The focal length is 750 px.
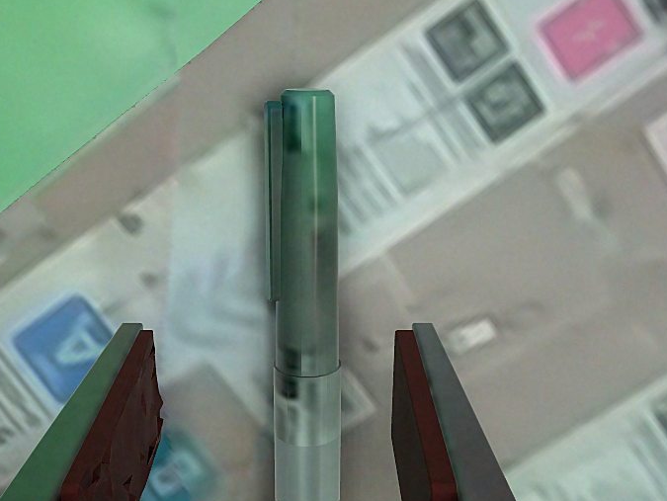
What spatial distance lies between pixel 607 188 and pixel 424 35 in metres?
0.05

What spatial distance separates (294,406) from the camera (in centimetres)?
15.4

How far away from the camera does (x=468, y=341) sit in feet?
0.54

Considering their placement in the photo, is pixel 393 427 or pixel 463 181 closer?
pixel 393 427

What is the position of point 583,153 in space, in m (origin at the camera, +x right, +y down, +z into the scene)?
(0.052, -0.020, 0.157)

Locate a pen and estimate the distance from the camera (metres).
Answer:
(308, 464), 0.157 metres

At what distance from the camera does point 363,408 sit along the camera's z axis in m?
0.17

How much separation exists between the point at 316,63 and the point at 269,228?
3.5 centimetres

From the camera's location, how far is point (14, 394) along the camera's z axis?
0.545 ft

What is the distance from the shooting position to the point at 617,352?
0.548 ft

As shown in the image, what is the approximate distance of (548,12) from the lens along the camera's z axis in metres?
0.15

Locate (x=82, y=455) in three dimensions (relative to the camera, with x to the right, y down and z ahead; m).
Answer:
(-0.031, 0.025, 0.092)

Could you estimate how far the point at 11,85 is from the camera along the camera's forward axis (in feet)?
0.49

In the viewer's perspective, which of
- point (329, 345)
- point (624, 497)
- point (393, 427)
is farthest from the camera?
point (624, 497)

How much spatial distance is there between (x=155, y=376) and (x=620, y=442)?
0.354 feet

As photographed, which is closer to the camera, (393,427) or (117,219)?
(393,427)

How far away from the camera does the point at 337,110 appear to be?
0.15 m
